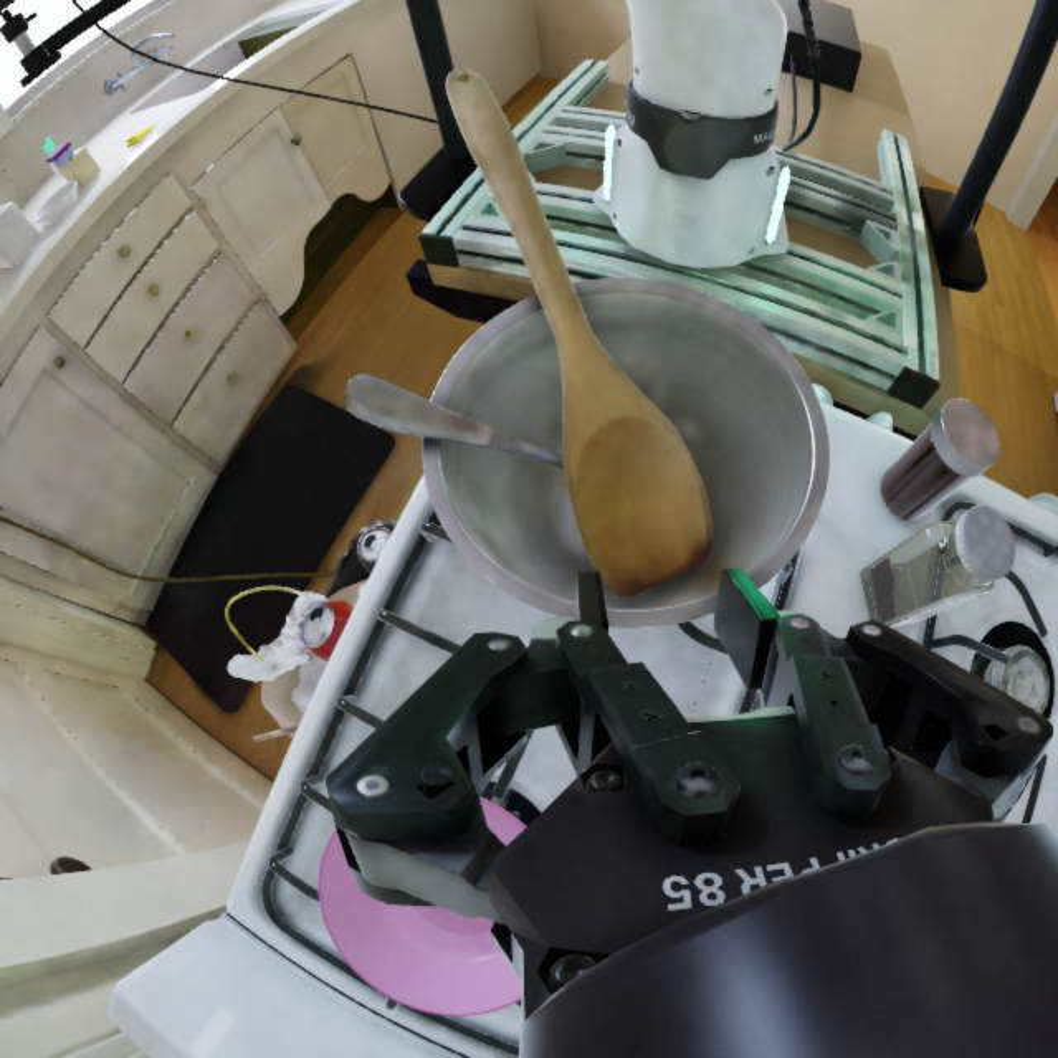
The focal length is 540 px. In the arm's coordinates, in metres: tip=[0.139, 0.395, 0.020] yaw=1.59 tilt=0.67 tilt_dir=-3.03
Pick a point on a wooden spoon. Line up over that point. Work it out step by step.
Wooden spoon: at (637, 465)
Where the gripper would land: (650, 612)
Error right in the image ~ 0.003 m
Error up in the image ~ 0.082 m
Image right, in the arm's axes = (cos(yaw), sin(yaw)) = (cos(1.59), sin(1.59)) = (-0.019, 1.000)
Image up, in the arm's axes = (-sin(yaw), cos(yaw)) = (-1.000, -0.019)
Move = error right * image right + error up * image up = 0.003 * (-0.019, 1.000) + 0.082 * (-1.000, -0.019) = (-0.082, 0.001) m
Goal = tip + move = (0.139, 0.395) + (-0.082, 0.001) = (0.057, 0.396) m
Distance to move = sqrt((-0.082)**2 + 0.001**2) = 0.082 m
Lined up before the move (within 0.02 m)? 0.082 >= 0.02, so no
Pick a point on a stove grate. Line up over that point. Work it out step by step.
Stove grate: at (956, 638)
Where the gripper would land: (650, 612)
Error right in the image ~ 0.209 m
Error up in the image ~ -0.010 m
Image right, in the arm's axes = (cos(yaw), sin(yaw)) = (cos(1.59), sin(1.59)) = (-0.019, 1.000)
Image up, in the arm's axes = (-sin(yaw), cos(yaw)) = (-1.000, -0.019)
Move = error right * image right + error up * image up = 0.209 * (-0.019, 1.000) + (-0.010) * (-1.000, -0.019) = (0.006, 0.209) m
Goal = tip + move = (0.139, 0.395) + (0.006, 0.209) = (0.145, 0.604) m
Distance to move = sqrt(0.006**2 + 0.209**2) = 0.209 m
Lined up before the move (within 0.02 m)? 0.209 >= 0.02, so no
